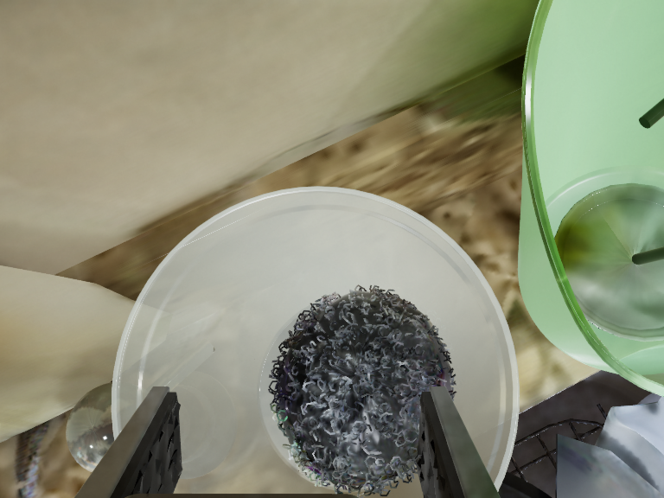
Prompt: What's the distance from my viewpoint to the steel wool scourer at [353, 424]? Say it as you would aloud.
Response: Two hundred thirty-one millimetres

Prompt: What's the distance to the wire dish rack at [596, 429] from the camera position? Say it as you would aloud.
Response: Four hundred forty-eight millimetres

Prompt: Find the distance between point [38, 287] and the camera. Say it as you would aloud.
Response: One hundred eighty millimetres

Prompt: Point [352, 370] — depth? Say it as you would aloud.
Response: Two hundred thirty-six millimetres

